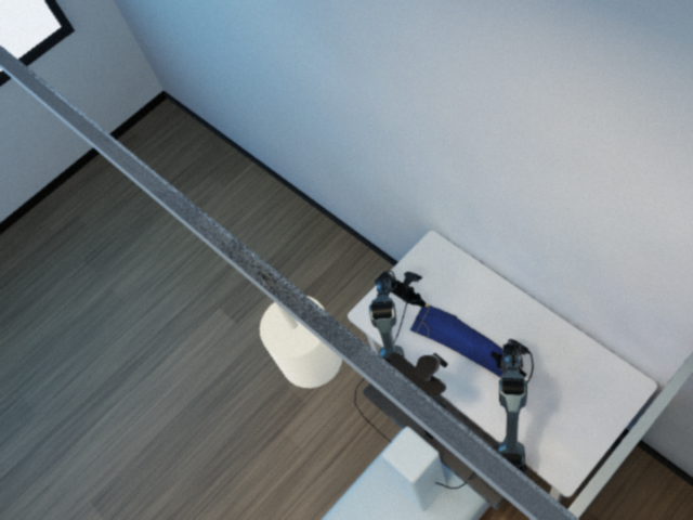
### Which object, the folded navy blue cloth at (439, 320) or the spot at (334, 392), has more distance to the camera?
The spot at (334, 392).

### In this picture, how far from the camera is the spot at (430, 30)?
Approximately 2.27 m.

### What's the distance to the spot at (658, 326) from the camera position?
Approximately 2.54 m.

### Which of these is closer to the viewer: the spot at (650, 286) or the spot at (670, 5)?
The spot at (670, 5).

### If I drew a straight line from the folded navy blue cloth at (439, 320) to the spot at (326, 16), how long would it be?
Approximately 1.35 m.

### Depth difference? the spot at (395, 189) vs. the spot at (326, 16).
Approximately 0.69 m.

